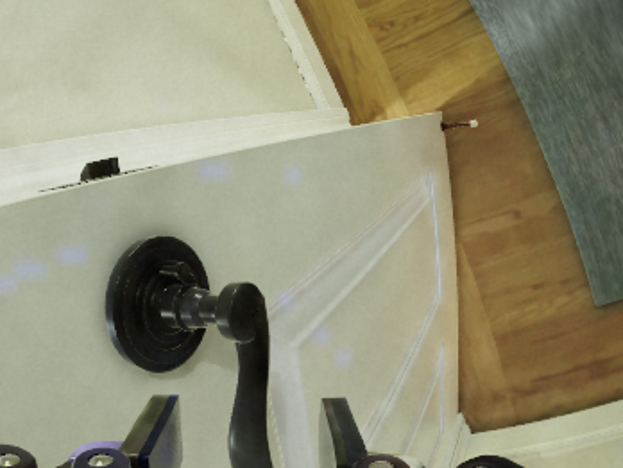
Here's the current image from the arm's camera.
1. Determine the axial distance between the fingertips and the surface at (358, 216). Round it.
The approach depth from the fingertips to the surface at (358, 216) is about 0.32 metres.
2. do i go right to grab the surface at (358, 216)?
yes
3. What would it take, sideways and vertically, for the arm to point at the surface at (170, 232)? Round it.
Lining up the fingers on the surface at (170, 232) means moving them 0.04 metres to the left and 0.05 metres up.
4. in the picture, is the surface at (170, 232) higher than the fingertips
Yes.
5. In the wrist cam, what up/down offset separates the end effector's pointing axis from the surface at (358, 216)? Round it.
To bring the jaws onto the surface at (358, 216) vertically in the wrist view, the gripper should travel 0.06 metres up.
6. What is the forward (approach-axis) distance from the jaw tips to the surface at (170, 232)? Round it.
The approach depth from the fingertips to the surface at (170, 232) is about 0.10 metres.
